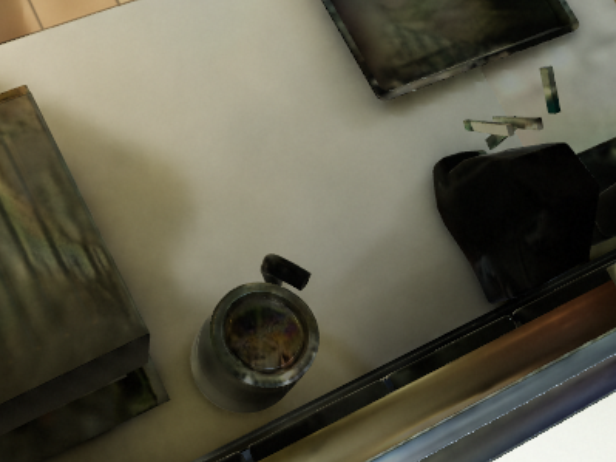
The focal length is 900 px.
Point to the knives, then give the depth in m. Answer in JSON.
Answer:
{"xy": [499, 125], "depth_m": 1.112}

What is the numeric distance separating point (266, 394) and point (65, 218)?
0.995ft

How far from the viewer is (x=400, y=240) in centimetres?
128.7

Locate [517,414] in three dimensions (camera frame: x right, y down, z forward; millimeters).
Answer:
(211, 185, 893)

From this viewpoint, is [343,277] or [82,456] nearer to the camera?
[82,456]

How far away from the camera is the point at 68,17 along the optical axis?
2302 mm

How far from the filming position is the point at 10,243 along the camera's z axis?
93.2cm

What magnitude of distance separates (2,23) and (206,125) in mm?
1218

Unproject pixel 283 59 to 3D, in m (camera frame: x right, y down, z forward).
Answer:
(-0.036, -0.254, 1.334)

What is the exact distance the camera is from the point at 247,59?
1.323 meters

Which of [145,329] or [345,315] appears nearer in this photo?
[145,329]

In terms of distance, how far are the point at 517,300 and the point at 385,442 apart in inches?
19.33

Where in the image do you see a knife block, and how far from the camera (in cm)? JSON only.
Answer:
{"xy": [487, 198], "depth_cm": 118.7}

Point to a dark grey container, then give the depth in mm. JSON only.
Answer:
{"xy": [235, 371], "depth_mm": 997}

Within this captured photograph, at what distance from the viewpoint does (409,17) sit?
138.9 cm

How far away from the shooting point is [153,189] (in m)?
1.241

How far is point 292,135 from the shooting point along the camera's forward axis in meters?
1.302

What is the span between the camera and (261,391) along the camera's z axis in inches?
40.22

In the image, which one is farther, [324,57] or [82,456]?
[324,57]

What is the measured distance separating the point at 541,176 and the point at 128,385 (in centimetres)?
58.7
